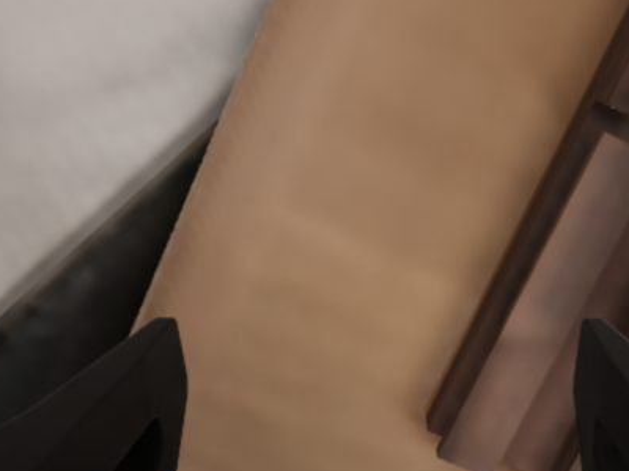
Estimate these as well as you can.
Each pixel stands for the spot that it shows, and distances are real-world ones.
Between the point at (66,432) and the point at (461,44), the distance is 174 mm.
Looking at the point at (269,225) and the point at (66,432), what sits nearer the lens is the point at (66,432).
From where the picture was taken, the point at (549,126) is about 243 mm away.
